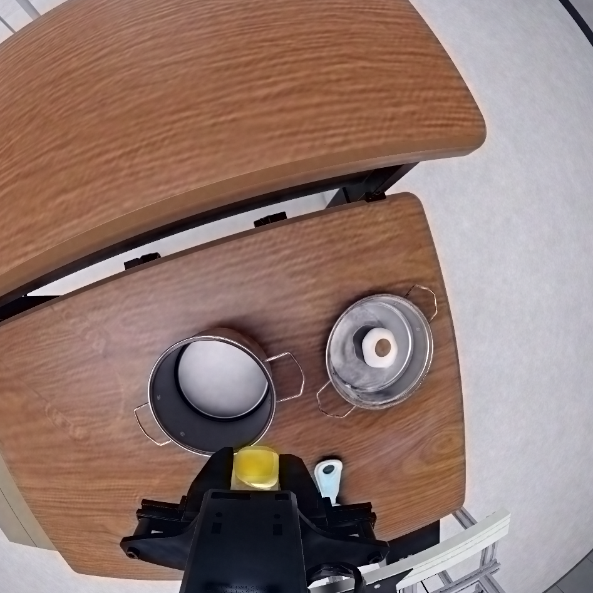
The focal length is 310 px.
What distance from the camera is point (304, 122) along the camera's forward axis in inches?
5.85

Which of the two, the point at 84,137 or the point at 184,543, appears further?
the point at 84,137

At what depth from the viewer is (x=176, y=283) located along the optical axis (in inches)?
10.49

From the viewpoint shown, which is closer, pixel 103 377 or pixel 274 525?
pixel 274 525

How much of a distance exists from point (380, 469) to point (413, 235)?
0.815ft

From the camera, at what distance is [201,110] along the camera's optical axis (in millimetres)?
143

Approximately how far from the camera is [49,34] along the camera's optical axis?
0.13 m

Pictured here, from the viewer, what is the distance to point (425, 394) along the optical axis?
29.3 cm

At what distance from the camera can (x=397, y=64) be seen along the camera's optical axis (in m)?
0.15

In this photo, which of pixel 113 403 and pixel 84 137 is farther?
pixel 113 403

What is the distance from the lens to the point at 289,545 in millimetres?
59

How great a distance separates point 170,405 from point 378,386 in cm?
19.4

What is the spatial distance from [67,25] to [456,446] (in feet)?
1.87

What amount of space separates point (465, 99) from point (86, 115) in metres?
0.25

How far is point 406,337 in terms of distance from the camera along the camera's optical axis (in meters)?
0.29

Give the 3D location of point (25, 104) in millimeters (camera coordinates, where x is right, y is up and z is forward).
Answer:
(-190, 143, 128)

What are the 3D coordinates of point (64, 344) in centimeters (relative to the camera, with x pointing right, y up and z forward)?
(-24.2, -5.0, 25.4)
